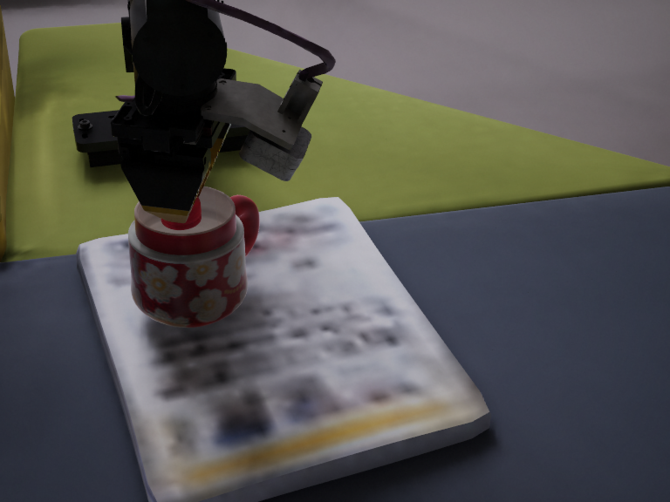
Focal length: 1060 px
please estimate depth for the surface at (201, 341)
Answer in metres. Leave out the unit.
0.827
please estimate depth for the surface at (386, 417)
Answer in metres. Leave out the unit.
0.756
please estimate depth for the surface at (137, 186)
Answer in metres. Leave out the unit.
0.762
